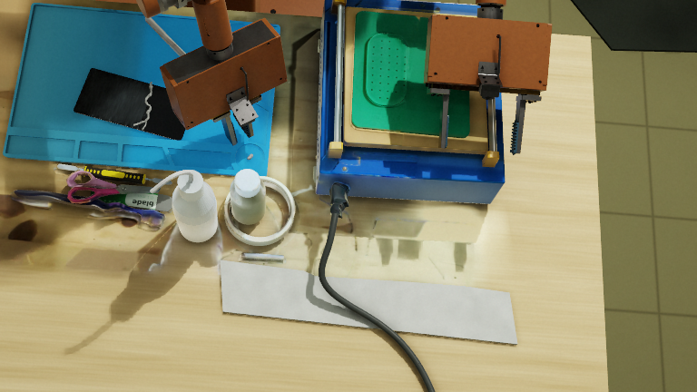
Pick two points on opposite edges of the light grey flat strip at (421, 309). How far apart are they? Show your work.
True span ≈ 7.4 cm
Edge pixels: (419, 333), (424, 283)
Apparent span = √((424 − 419)² + (333 − 283)²) = 50 px
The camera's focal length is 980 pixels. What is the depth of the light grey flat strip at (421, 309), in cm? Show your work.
Distance from the camera = focal length × true span ÷ apparent span = 980 × 7.4 ÷ 50 = 145.0 cm
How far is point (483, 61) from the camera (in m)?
1.280
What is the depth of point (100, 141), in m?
1.437
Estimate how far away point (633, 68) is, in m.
2.430
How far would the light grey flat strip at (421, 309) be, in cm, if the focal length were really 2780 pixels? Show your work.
Distance from the camera = focal length × true span ÷ apparent span = 2780 × 7.4 ÷ 50 = 411.4 cm
